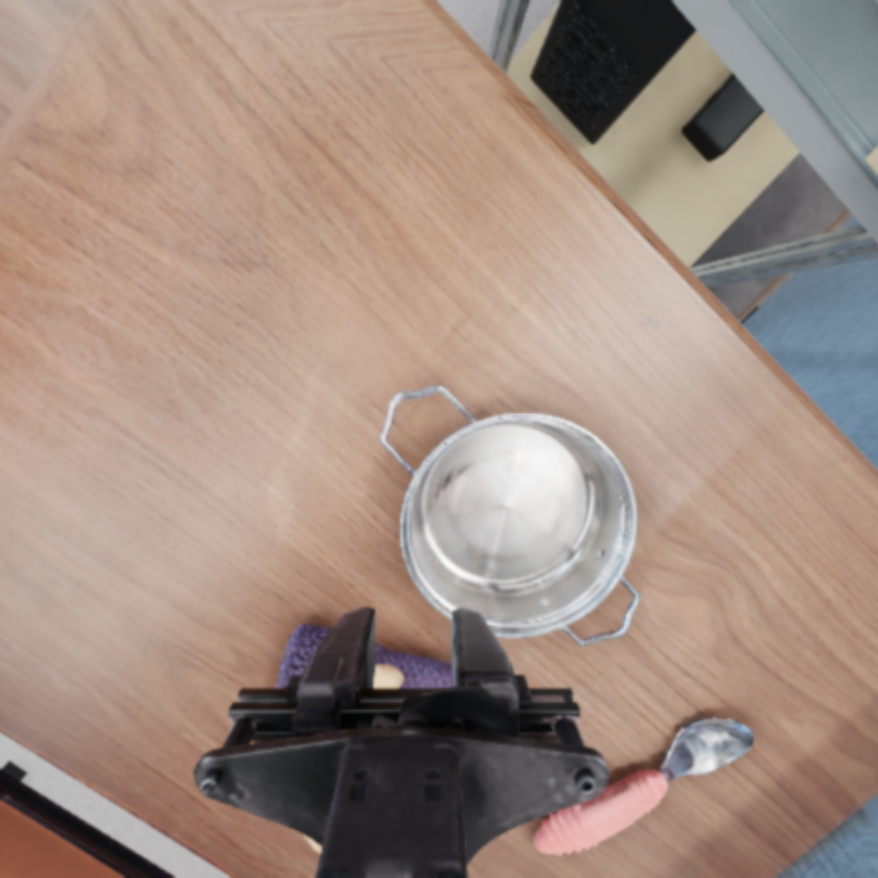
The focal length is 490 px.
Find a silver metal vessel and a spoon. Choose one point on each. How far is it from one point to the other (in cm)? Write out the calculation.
Silver metal vessel: pixel (535, 558), depth ≈ 23.9 cm
Spoon: pixel (692, 754), depth ≈ 26.2 cm
Gap in the image plane ≈ 14.3 cm
Depth gap = 26.2 - 23.9 = 2.3 cm
Distance = √(gap in the image plane² + depth gap²) = √(14.3² + 2.3²) = 14.5 cm
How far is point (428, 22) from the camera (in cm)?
19.4
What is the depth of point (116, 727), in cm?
25.3
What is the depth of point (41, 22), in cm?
19.1
